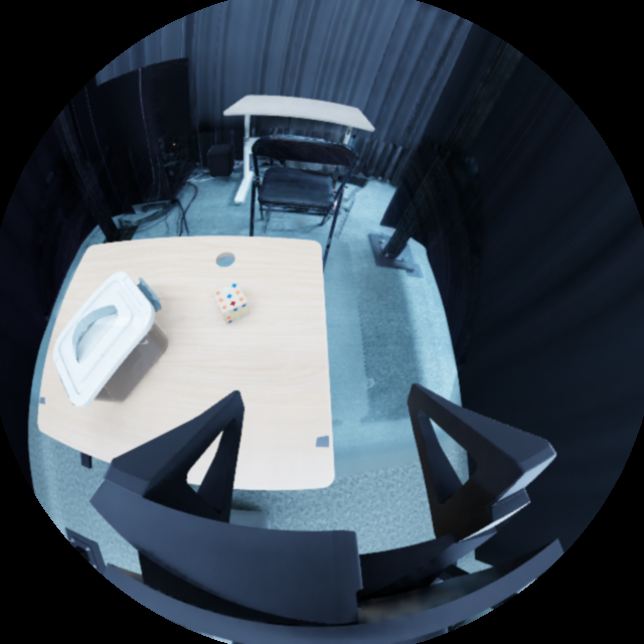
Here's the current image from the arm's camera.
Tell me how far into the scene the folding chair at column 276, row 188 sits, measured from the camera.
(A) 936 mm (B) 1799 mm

(A)

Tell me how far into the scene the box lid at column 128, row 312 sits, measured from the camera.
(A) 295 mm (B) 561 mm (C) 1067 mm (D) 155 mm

(A)

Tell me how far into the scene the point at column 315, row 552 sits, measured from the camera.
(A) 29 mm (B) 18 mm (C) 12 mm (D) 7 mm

(A)

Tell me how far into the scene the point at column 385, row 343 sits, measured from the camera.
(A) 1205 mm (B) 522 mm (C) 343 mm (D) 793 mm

(A)

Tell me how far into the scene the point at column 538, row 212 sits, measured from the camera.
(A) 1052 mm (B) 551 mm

(B)

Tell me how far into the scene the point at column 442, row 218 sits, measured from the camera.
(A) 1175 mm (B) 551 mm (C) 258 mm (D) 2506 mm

(A)

